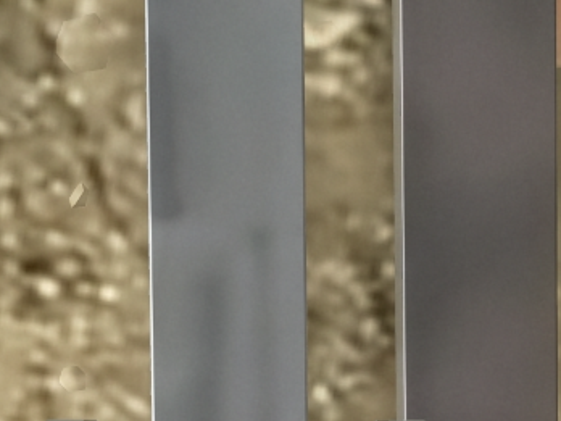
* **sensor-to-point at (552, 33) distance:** 23 centimeters.
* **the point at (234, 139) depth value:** 22 centimeters.
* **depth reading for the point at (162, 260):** 22 centimeters.
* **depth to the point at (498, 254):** 23 centimeters.
